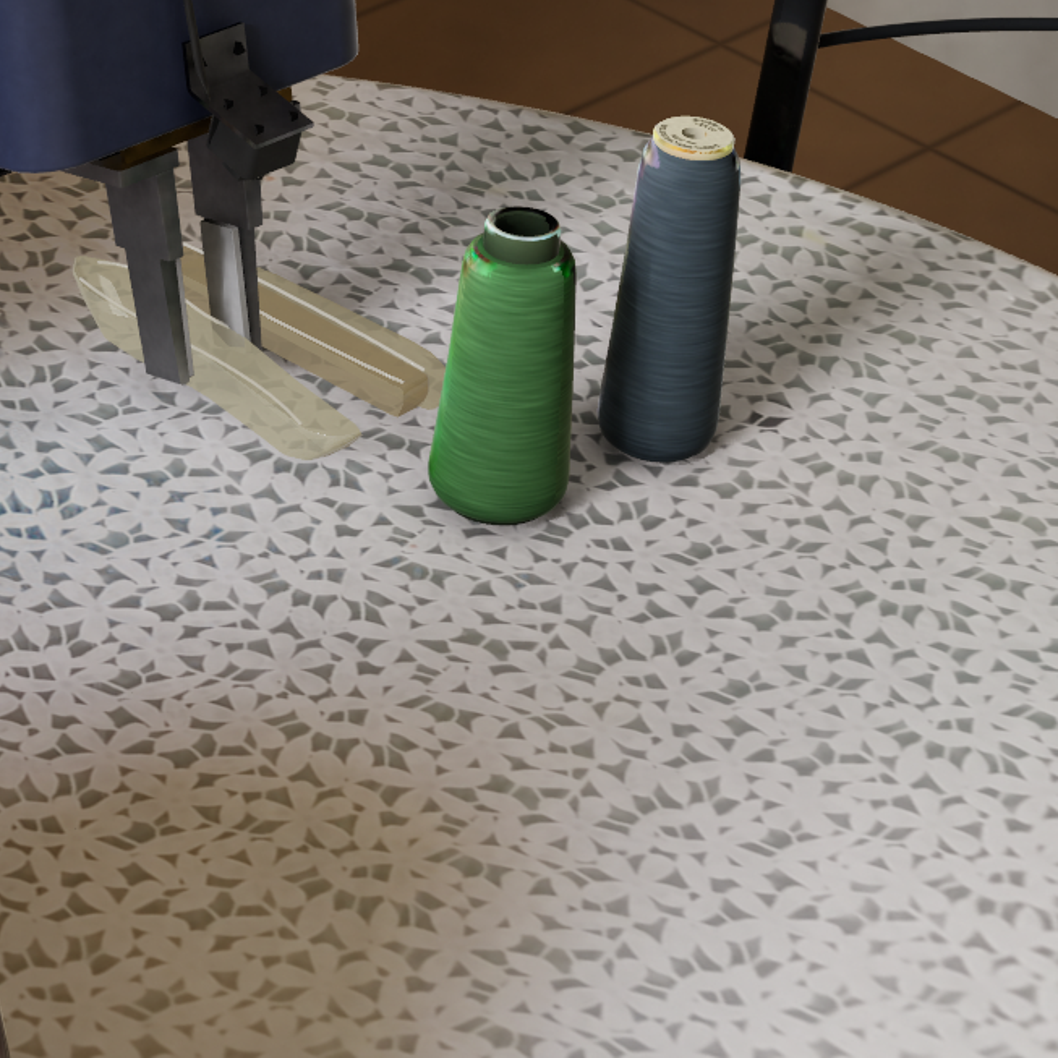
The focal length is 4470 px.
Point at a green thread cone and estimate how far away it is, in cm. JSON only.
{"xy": [507, 454], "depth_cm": 154.2}
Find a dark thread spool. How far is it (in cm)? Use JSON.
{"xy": [691, 200], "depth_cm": 154.9}
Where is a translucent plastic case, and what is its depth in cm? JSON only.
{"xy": [379, 379], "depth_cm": 161.3}
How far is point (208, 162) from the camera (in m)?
1.59
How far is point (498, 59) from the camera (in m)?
3.44
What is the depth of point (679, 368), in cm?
158.2
